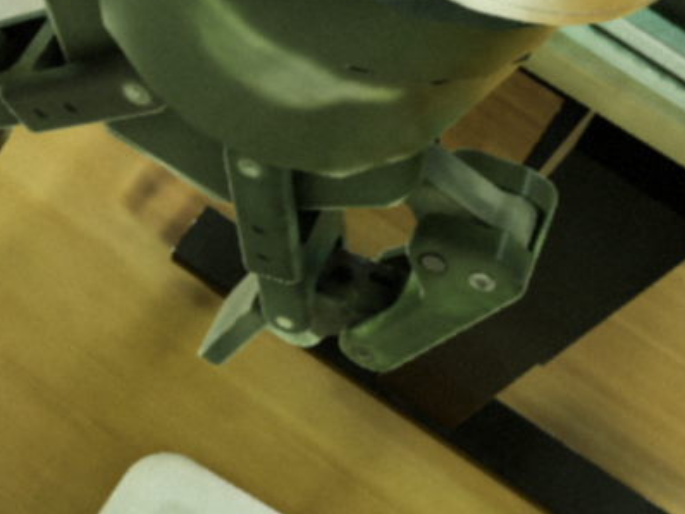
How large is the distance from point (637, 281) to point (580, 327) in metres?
0.103

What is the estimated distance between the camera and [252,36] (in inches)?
6.81

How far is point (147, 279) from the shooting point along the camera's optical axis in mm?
1362

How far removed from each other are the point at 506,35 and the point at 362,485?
1190 mm

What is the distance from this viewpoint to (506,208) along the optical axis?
0.243m

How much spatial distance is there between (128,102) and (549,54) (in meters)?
0.478

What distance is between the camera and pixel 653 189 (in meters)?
0.731

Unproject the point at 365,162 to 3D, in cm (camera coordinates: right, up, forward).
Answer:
(0.4, 1.5, 20.1)

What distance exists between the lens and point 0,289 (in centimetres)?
132.3

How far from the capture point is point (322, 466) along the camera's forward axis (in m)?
1.327

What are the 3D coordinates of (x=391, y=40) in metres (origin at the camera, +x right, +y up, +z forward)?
(0.007, 0.030, 0.168)

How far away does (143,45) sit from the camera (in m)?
0.189

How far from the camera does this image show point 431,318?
25.6 centimetres

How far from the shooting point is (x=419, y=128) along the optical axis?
7.70 inches

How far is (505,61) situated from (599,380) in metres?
1.290

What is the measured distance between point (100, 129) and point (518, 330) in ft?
2.125

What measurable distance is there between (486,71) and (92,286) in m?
1.204

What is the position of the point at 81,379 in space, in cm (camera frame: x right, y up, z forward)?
(-28.4, -13.3, 130.6)
